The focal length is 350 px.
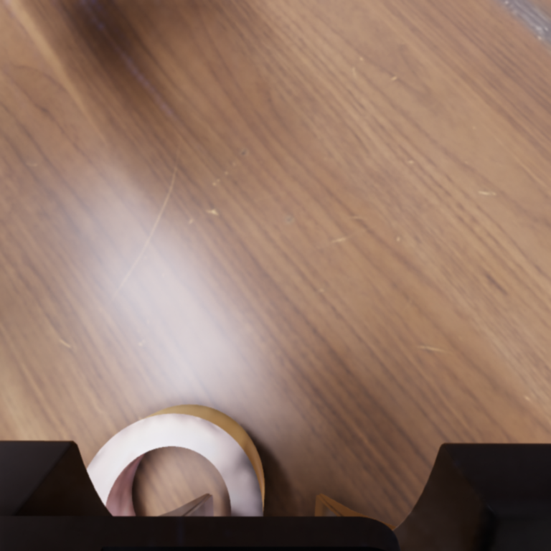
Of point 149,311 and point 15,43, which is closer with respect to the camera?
point 149,311

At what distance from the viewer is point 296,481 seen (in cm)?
15.6

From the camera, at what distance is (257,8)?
0.696 ft

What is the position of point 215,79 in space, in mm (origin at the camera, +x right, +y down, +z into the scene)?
(-34, -111, 201)

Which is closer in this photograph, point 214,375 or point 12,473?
point 12,473

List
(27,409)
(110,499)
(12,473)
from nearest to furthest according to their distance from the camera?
(12,473)
(110,499)
(27,409)

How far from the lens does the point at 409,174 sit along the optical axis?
18.9 cm

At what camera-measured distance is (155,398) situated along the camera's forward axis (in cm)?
16.3

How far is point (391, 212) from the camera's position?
0.603ft

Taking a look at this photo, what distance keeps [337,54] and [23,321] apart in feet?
0.724

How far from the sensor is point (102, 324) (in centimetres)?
17.0

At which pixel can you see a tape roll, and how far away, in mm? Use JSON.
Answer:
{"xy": [245, 488], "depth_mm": 131}

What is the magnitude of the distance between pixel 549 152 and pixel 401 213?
0.091 meters

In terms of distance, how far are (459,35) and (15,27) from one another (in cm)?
26.2

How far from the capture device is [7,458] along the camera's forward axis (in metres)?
0.044

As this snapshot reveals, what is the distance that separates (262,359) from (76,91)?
18.1 cm

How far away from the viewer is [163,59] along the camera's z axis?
20.4cm

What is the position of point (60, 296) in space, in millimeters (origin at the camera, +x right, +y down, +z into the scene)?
(-105, 10, 173)
